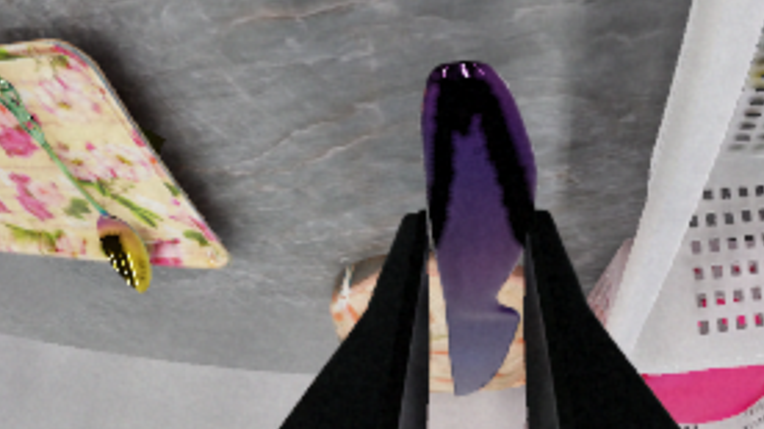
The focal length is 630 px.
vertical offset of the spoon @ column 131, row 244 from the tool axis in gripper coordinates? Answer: In the end effector's frame, the vertical correction needed to align with the spoon @ column 131, row 244 is 176 millimeters down.
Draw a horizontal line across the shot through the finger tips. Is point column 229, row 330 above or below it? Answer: In the shot, point column 229, row 330 is below the finger tips.
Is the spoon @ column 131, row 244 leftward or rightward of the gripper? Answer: Left, I think.
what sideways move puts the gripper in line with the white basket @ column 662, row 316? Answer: Roughly 90 millimeters right for the white basket @ column 662, row 316.
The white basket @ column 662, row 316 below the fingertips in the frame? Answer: Yes.
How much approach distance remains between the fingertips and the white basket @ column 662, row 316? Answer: 106 millimeters more.
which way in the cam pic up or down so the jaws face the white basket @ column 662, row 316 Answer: Move down in the image.
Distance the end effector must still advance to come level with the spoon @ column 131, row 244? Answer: About 201 millimeters, forward only.
